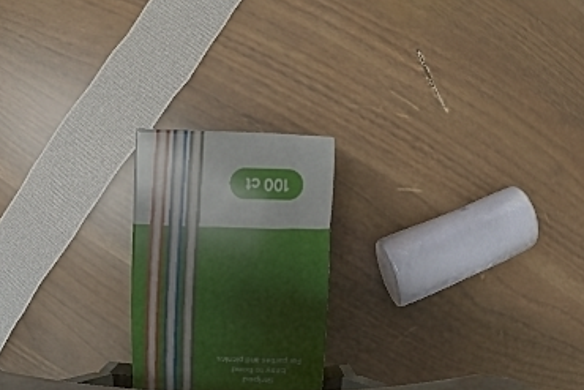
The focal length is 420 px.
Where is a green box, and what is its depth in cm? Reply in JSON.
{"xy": [264, 232], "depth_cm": 15.5}
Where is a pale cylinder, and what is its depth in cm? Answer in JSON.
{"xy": [444, 262], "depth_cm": 18.0}
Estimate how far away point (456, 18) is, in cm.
21.2
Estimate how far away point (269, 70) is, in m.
0.214
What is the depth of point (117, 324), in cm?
21.3
